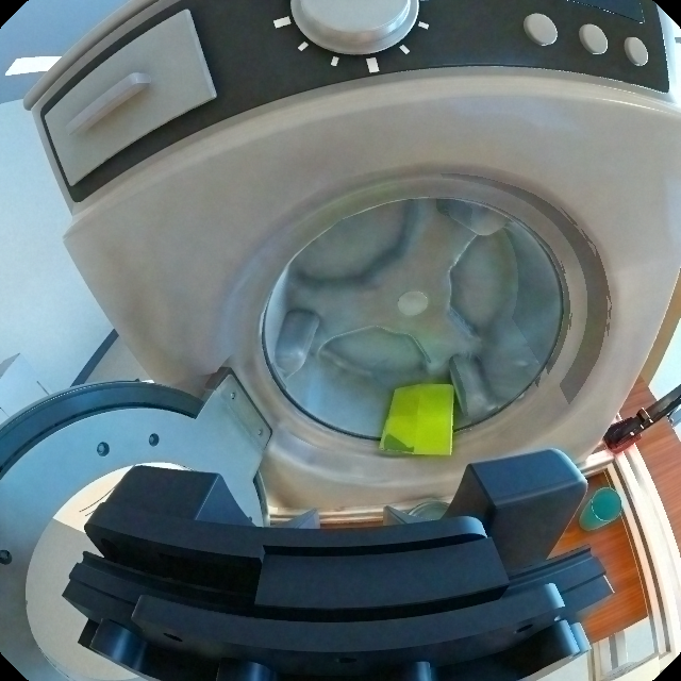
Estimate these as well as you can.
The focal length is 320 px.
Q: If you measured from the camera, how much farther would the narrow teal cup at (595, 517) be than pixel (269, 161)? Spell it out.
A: One hundred millimetres
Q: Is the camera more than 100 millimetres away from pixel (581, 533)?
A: Yes
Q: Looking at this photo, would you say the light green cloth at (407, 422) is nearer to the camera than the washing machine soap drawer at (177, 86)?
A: No
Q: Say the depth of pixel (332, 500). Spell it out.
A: Three hundred nine millimetres
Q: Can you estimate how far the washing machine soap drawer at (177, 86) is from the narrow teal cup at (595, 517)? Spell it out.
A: Four hundred fifty millimetres
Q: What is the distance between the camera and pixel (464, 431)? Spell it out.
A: Two hundred eighty-three millimetres
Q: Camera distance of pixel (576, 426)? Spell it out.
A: Two hundred twenty-two millimetres
